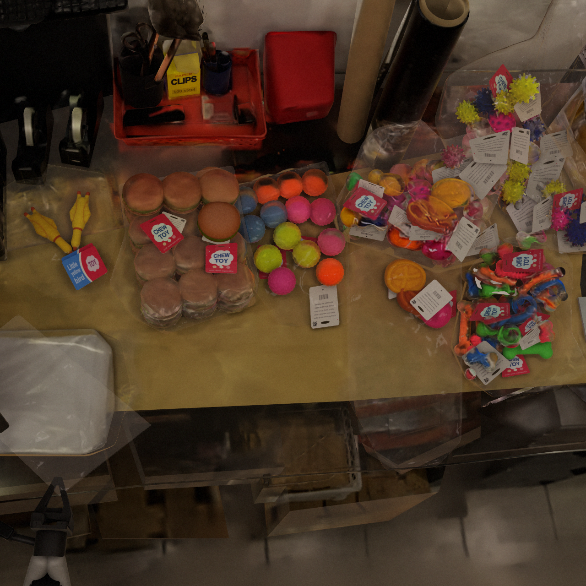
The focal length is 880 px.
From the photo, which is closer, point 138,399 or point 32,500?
point 138,399

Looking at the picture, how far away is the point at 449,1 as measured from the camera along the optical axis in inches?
64.87

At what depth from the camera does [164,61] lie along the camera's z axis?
1871 millimetres

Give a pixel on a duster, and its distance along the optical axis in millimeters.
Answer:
(176,24), 1748 millimeters

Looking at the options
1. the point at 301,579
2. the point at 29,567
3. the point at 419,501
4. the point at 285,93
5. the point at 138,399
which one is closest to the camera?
the point at 29,567

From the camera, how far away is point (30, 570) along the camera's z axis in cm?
158.7

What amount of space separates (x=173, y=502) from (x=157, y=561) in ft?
0.526

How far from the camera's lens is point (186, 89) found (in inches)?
80.48

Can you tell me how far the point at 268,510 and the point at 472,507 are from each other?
62.4 centimetres

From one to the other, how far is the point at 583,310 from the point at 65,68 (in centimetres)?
126.5

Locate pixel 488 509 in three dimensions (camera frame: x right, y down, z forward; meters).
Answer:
(0.576, 0.638, 2.577)

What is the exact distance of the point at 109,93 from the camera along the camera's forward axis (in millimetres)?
2034

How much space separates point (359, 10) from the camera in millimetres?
1735

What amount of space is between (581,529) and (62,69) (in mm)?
1927

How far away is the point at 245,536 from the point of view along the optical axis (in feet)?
8.074

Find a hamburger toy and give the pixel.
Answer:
(139, 189)

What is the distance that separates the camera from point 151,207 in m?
1.805

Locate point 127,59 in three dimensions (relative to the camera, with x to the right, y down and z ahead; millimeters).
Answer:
(-375, -530, 1984)

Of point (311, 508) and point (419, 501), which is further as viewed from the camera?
point (419, 501)
